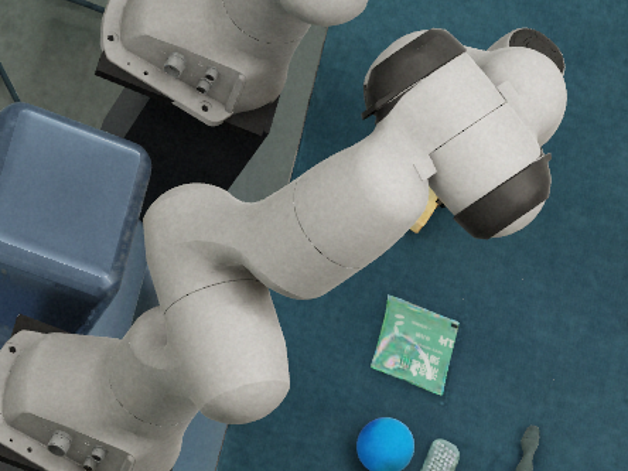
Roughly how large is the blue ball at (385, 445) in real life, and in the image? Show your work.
Physical size ≈ 6.4 cm
Edge pixels: (365, 466), (405, 425)
Size in pixels = √((405 - 365)² + (466 - 425)²) = 57 px
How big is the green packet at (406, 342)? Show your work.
Physical size ≈ 8.7 cm
Edge pixels: (379, 336), (451, 353)
Size in pixels = √((451 - 379)² + (353 - 336)²) = 74 px
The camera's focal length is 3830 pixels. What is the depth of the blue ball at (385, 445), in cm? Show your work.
Depth = focal length · physical size / size in pixels = 3830 · 6.4 / 57 = 430.0 cm
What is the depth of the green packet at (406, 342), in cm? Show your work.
Depth = focal length · physical size / size in pixels = 3830 · 8.7 / 74 = 450.3 cm
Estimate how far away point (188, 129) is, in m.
4.441
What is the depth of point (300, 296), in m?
3.794
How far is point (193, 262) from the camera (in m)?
3.846
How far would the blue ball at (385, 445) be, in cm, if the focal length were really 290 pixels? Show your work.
Depth = focal length · physical size / size in pixels = 290 · 6.4 / 57 = 32.6 cm
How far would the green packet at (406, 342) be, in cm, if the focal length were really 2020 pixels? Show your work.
Depth = focal length · physical size / size in pixels = 2020 · 8.7 / 74 = 237.5 cm
